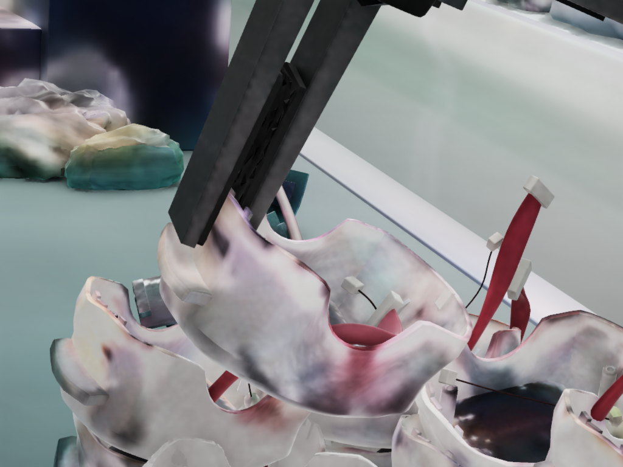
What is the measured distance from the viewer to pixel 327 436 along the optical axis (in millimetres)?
726

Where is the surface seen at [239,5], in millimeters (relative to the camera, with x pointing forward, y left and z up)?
(2359, 80, 253)

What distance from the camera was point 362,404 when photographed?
0.58 metres

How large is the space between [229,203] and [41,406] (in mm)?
397

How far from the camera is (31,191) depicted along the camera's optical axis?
137.3cm

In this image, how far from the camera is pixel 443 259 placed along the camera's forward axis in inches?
49.97

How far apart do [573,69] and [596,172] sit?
18.74 inches

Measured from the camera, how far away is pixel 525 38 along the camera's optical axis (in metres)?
2.20

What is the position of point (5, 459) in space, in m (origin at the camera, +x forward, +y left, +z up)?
(0.877, 0.126, -0.093)

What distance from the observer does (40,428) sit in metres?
0.92

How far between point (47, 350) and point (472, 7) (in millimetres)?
1472

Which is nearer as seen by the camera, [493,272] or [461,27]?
[493,272]

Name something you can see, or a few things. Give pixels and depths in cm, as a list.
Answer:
- white housing (370, 293): 63.7 cm
- bag (135, 156): 139.8 cm

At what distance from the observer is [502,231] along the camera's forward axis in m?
1.36

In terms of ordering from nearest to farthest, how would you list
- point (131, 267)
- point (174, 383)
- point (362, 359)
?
point (362, 359), point (174, 383), point (131, 267)

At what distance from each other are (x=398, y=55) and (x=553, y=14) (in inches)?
18.11

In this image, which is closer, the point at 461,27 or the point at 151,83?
the point at 151,83

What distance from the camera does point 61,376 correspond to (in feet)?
2.22
